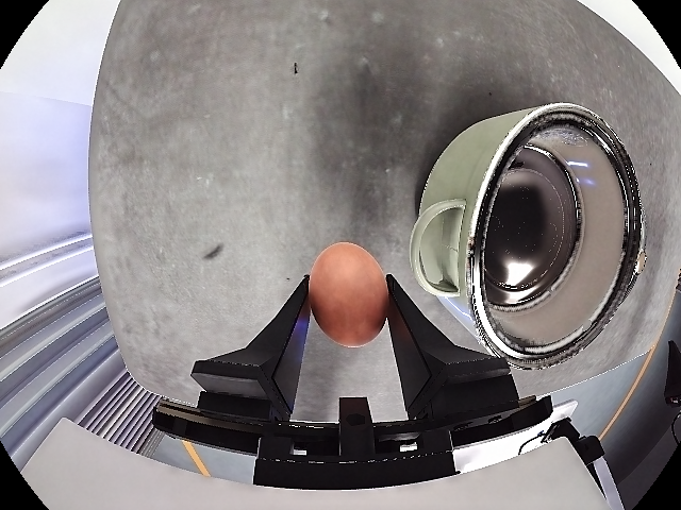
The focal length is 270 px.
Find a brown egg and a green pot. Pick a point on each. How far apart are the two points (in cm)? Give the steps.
Brown egg: at (345, 284), depth ≈ 12.0 cm
Green pot: at (568, 250), depth ≈ 24.7 cm
Difference across the image ≈ 28.2 cm
Depth difference = 24.7 − 12.0 = 12.7 cm
Distance = √(difference across the image² + depth difference²) = √(28.2² + 12.7²) = 30.9 cm
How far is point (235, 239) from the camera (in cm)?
29.5
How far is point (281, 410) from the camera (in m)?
0.100
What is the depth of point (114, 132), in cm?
25.5
